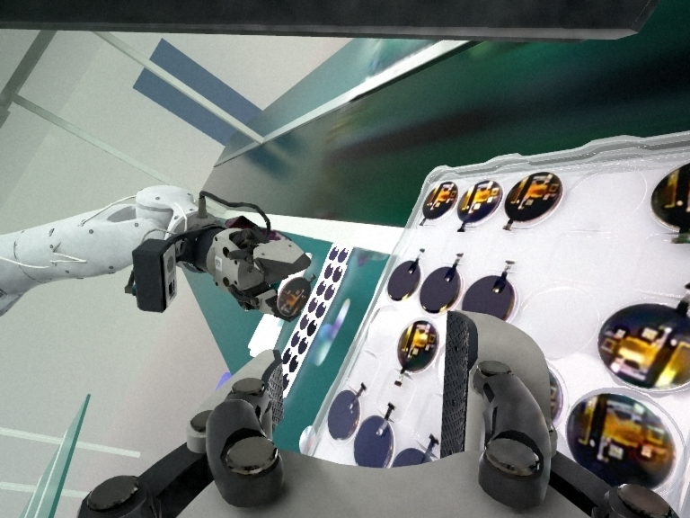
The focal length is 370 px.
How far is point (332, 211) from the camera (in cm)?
98.5
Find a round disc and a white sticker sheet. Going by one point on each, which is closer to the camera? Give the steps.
Round disc: pixel (296, 295), depth ≈ 39.4 cm
White sticker sheet: pixel (300, 343), depth ≈ 79.0 cm
Depths: 39.4 < 79.0
Answer: round disc
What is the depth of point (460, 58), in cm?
81.3
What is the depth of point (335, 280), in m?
0.790
